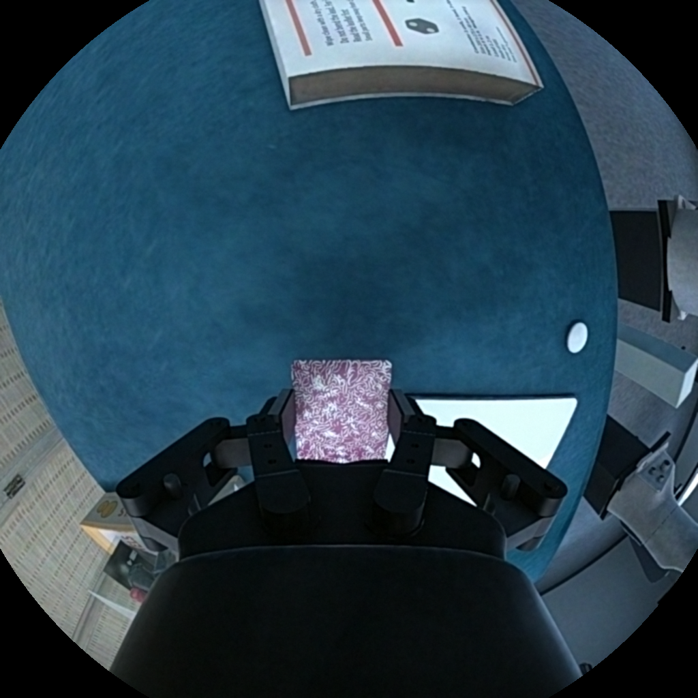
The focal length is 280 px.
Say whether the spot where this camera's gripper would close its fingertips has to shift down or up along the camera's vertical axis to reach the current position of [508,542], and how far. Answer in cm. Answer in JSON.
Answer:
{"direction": "down", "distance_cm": 2.0}

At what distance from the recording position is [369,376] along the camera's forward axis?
153 mm

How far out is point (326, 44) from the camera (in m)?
0.09

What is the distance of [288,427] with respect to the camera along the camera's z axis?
0.13 metres

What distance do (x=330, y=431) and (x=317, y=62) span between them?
0.22m

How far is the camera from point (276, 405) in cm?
12.6

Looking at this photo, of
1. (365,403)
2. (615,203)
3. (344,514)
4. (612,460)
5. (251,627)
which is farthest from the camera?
(615,203)

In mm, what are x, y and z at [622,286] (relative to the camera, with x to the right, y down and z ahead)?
(426, -97, 273)

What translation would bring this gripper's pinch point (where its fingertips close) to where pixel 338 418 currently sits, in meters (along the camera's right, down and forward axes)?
(-0.002, 0.008, 0.006)

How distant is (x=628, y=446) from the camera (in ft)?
1.22

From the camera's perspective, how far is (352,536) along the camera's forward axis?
0.174ft

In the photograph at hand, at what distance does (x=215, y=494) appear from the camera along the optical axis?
89 millimetres

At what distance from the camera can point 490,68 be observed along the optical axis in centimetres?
9.5

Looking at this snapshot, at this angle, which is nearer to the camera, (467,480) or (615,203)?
(467,480)

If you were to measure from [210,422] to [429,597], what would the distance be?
0.10m

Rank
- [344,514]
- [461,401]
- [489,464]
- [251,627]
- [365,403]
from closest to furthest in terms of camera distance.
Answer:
[251,627], [344,514], [489,464], [365,403], [461,401]

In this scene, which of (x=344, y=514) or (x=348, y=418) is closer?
(x=344, y=514)

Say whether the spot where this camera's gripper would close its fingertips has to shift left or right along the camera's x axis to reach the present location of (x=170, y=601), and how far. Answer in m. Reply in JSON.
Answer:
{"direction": "left", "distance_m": 0.016}

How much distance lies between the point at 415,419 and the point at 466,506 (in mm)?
52

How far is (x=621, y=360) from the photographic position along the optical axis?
396 millimetres

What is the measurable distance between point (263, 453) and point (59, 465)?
64.5cm

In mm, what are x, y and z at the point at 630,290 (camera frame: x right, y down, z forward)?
(428, -89, 257)

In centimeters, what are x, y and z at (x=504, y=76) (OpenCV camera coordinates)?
(10.2, -17.9, 9.6)

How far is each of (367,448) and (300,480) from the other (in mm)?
107

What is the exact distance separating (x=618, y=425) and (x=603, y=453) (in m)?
0.11

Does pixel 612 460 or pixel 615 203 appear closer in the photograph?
pixel 612 460

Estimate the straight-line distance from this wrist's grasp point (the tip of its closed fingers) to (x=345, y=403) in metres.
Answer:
0.005
